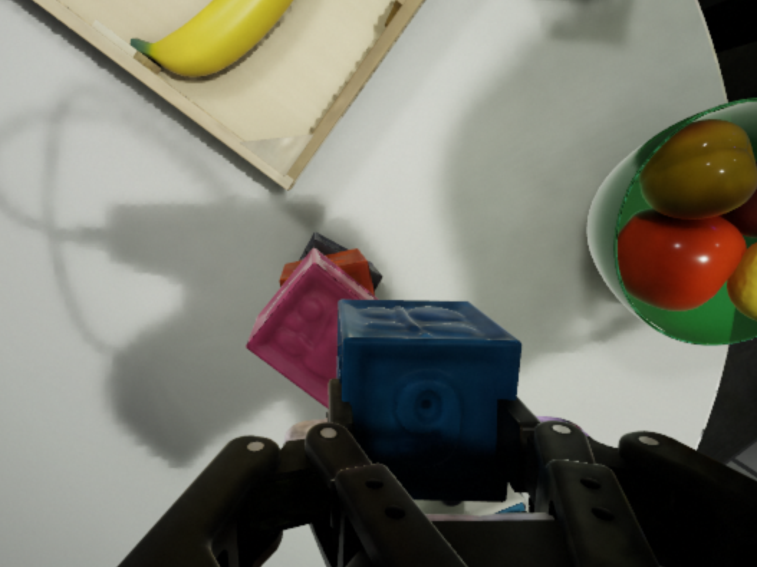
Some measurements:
(1) How do I reposition the tool tip sideways and up or down so it's aimed at the orange-red block seen at column 356, row 259? [cm] Return JSON. Count right and down as positive.
Solution: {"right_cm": -1.2, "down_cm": -3.3}
(2) What is the depth gap between the gripper fingertips and the orange-red block seen at column 356, row 259, along the approach direction only? [cm] Return JSON.
Solution: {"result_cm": 12.6}
